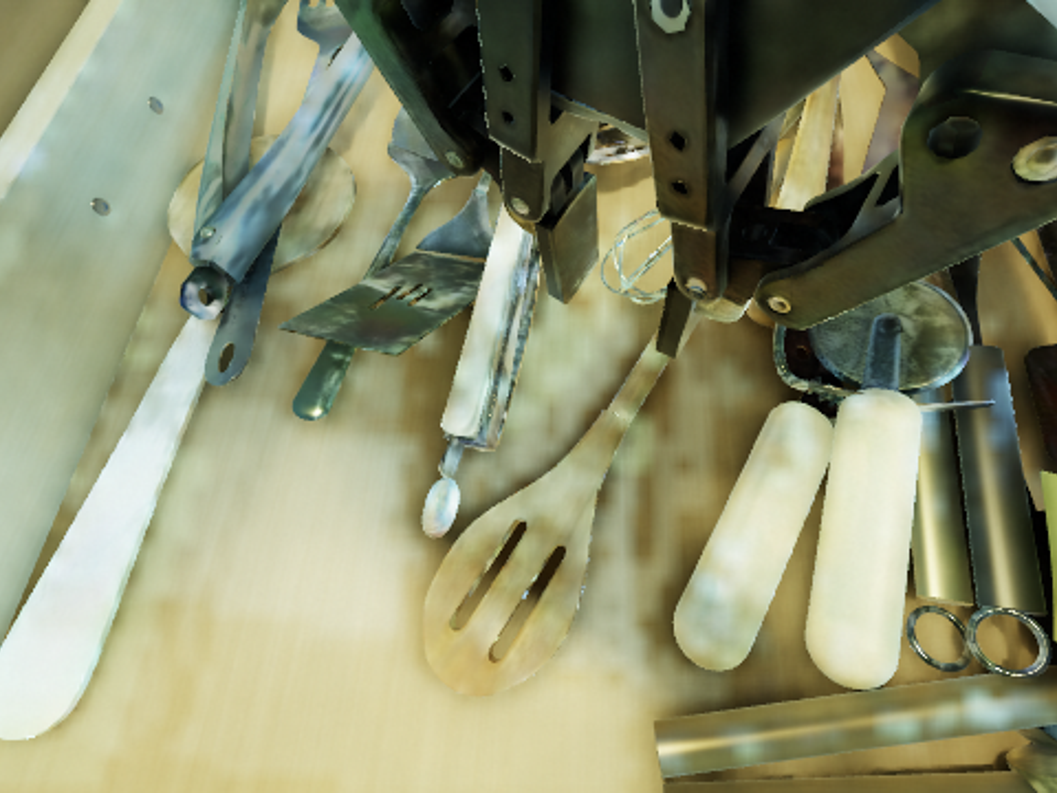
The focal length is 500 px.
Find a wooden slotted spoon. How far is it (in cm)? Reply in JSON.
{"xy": [476, 668], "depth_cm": 18.3}
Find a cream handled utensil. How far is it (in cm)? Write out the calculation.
Position in the image: (758, 540)
Opposite edges: (705, 669), (816, 354)
Span in the image = sqrt((816 - 705)**2 + (669 - 354)**2) = 334 px
Real span ~ 13.8 cm
Depth = focal length * real span / span in the image = 500 * 13.8 / 334 = 20.7 cm
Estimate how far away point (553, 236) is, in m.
0.132
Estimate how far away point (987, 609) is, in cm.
17.5
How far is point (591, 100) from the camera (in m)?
0.089
